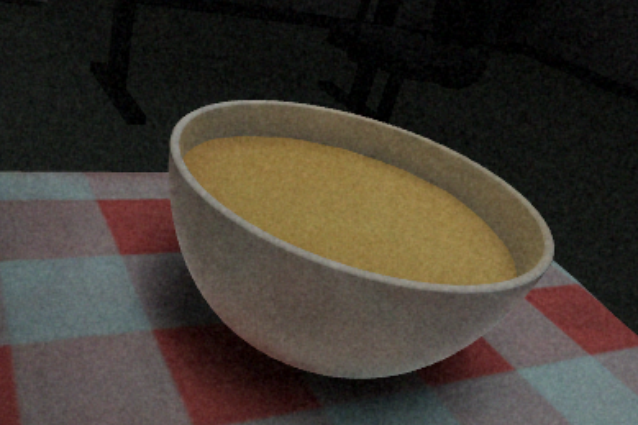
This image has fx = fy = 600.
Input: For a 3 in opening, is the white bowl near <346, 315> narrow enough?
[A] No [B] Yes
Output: A
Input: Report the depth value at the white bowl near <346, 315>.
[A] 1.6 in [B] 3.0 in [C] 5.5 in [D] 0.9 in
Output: C
